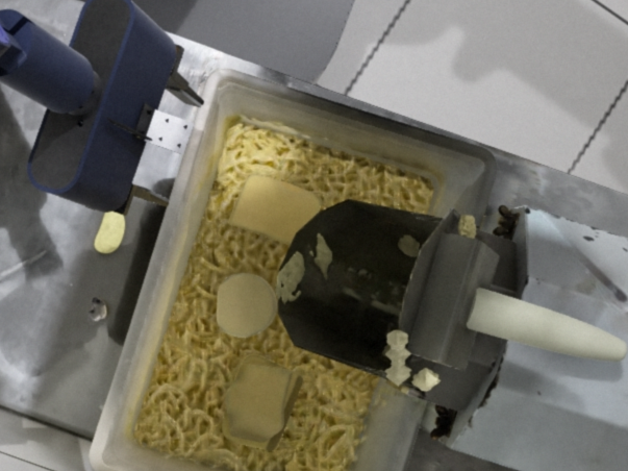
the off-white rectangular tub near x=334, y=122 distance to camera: 1059 mm.
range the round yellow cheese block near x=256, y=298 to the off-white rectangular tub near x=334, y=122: 213 mm.
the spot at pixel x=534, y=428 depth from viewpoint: 866 mm.
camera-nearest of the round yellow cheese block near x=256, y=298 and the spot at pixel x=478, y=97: The round yellow cheese block near x=256, y=298.
